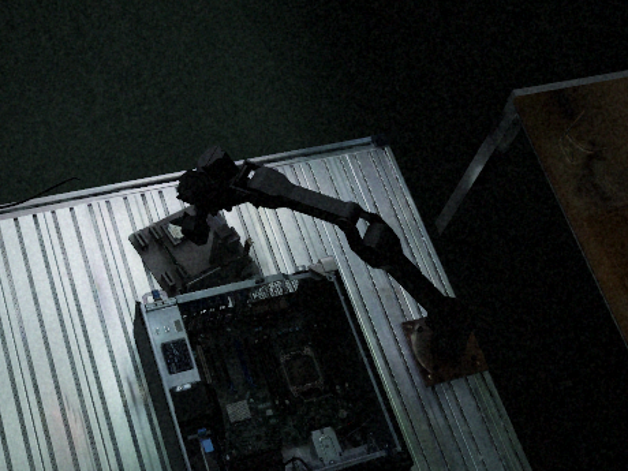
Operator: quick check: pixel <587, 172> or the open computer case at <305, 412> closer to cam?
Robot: the open computer case at <305, 412>
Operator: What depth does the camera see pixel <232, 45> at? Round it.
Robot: 3.6 m
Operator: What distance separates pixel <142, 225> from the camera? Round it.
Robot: 2.2 m
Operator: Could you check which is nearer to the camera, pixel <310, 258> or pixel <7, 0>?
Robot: pixel <310, 258>
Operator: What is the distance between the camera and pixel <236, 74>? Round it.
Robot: 3.5 m
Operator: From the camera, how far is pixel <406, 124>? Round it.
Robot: 3.6 m
